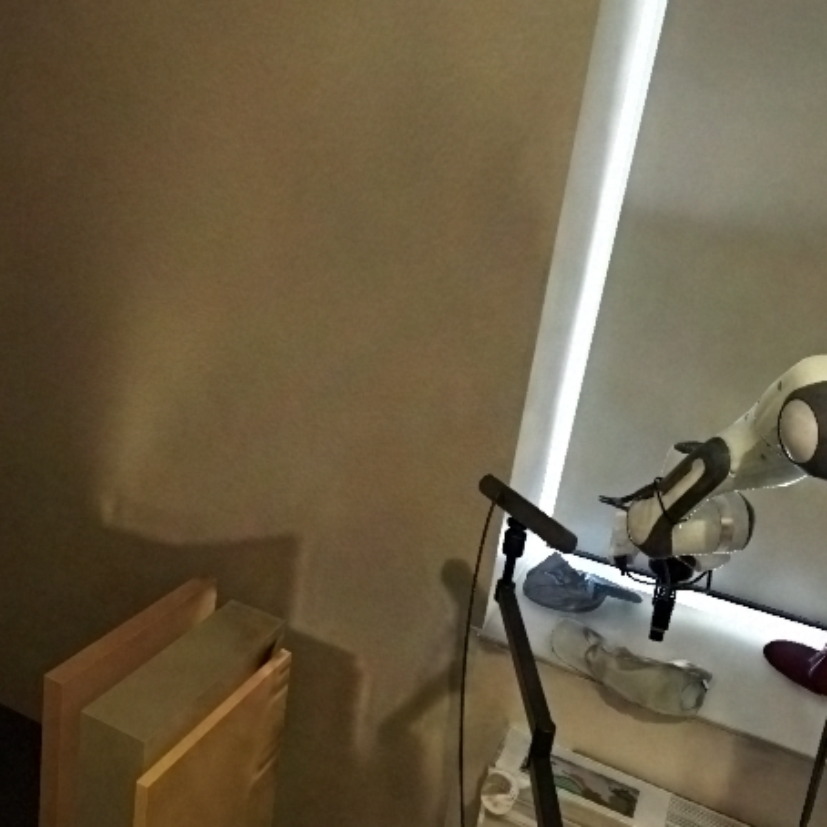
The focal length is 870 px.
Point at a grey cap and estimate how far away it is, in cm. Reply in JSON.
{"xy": [616, 673], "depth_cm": 149.5}
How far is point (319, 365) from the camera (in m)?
1.657
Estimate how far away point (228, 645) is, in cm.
161.6
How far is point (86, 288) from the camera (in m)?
1.855
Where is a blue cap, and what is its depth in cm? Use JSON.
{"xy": [574, 594], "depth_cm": 167.4}
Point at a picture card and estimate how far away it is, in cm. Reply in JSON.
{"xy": [574, 773], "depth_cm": 153.4}
